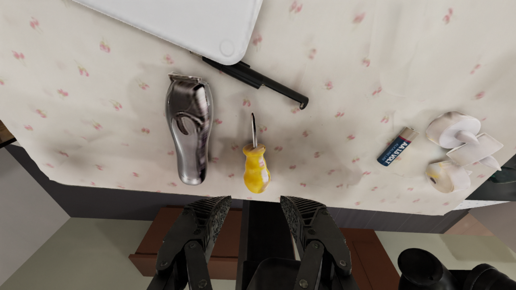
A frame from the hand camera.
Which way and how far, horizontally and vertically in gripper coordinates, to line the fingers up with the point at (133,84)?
0.121 m left / 0.113 m up
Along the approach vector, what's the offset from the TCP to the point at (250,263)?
0.170 m
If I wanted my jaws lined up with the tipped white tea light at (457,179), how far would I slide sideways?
0.228 m right
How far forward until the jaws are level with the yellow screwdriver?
0.010 m
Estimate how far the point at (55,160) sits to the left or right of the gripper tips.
0.259 m left
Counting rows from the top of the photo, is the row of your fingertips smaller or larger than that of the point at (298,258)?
smaller
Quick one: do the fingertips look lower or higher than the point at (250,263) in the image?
higher
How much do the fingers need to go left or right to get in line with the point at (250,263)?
0.016 m left
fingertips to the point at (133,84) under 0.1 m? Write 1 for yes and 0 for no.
0
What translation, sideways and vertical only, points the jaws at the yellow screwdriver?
0.003 m left / 0.031 m up
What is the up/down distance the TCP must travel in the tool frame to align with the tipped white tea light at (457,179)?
0.013 m up
